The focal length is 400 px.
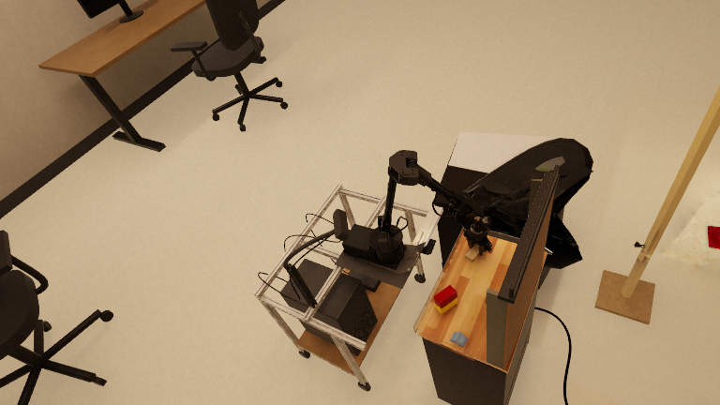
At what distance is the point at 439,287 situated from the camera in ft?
3.959

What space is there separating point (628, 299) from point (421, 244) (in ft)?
3.019

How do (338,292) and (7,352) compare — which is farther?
(7,352)

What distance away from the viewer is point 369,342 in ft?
5.007

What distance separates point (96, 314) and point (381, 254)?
166.9 cm

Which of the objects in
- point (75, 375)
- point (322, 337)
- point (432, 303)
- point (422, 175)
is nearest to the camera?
point (422, 175)

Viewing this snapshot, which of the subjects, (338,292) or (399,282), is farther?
(338,292)

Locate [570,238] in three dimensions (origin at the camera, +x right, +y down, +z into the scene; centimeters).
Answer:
(72.6, 12.4, 138.9)

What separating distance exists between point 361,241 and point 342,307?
0.748ft

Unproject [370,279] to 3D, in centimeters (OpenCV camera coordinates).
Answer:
(4.5, 32.1, 167.0)

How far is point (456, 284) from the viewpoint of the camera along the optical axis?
120.0cm

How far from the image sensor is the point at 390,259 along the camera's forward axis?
1239 mm

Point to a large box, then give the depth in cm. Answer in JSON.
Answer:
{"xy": [488, 153], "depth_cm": 161.4}

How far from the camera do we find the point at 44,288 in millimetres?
1752

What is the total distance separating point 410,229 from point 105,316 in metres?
1.669

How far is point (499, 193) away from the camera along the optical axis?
138.0cm

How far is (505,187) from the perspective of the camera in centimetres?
139.6

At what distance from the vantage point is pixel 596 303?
5.207 feet
